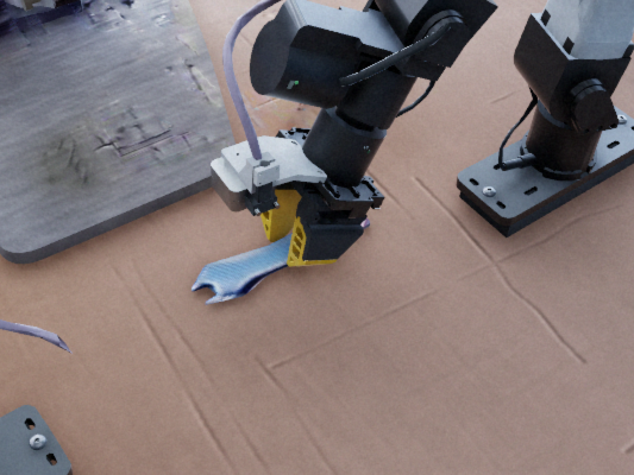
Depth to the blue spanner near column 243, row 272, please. 83.1 cm
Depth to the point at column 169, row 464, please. 71.2 cm
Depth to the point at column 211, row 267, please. 83.2 cm
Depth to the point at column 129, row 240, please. 85.7 cm
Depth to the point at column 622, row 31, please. 77.4 cm
